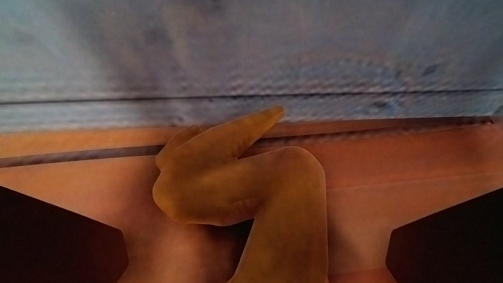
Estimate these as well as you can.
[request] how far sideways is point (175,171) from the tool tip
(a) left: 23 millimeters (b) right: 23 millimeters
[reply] a
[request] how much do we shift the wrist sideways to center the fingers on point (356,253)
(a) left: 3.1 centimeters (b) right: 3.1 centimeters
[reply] b
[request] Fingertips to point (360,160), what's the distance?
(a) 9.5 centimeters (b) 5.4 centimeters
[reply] b
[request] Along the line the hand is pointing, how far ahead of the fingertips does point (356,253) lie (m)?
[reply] 0.007 meters
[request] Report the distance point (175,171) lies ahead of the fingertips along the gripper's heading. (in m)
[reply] 0.008 meters
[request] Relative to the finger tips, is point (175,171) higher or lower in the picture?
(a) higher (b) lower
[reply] a
